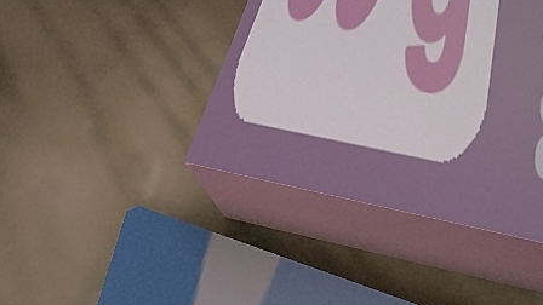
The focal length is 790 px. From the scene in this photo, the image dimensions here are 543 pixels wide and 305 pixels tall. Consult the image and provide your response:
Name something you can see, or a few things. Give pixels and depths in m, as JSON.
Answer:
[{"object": "flat blue box", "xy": [170, 299], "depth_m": 0.148}, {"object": "purple box", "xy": [469, 52], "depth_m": 0.134}]

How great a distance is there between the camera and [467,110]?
0.427ft

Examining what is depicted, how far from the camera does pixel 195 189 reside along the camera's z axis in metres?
0.17

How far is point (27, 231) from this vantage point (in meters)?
0.17

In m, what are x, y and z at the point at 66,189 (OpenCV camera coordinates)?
(-0.046, 0.008, 0.176)

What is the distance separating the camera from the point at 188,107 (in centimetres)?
17.9

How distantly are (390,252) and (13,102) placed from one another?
94mm

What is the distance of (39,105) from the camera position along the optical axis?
184 mm

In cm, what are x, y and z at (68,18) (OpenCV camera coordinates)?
(-4.9, -3.2, 19.1)

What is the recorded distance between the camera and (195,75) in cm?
18.1

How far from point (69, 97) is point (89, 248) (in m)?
0.04

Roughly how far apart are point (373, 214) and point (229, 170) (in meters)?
0.03

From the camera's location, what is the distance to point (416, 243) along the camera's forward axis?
144mm

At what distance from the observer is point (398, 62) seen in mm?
135
